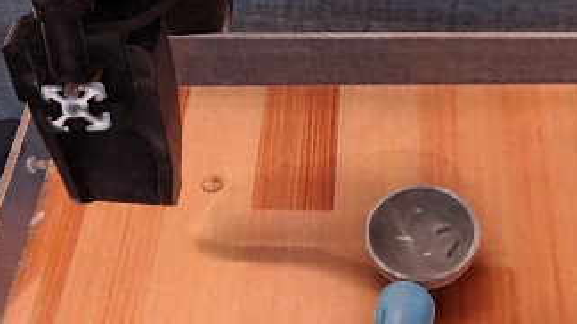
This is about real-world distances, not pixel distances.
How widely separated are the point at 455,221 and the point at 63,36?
0.205m

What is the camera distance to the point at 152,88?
0.621 ft

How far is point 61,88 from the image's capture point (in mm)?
182

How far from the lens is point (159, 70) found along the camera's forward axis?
0.190 metres

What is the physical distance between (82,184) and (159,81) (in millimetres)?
41

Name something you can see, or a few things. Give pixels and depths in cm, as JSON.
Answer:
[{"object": "blue-handled grey spoon", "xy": [431, 246], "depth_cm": 35.7}]

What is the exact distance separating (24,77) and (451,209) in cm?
19.4

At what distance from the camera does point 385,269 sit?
33.6 centimetres

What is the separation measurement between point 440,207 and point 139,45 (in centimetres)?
19.2

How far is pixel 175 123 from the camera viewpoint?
0.208 m

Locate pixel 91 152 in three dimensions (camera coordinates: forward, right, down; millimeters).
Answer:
(216, -41, -2)

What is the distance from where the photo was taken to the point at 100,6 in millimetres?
184

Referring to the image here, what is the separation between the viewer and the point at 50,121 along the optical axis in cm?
18.8

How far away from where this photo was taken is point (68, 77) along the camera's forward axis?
0.596 feet

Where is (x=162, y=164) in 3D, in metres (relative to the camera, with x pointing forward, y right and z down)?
(0.207, -0.025, 0.001)
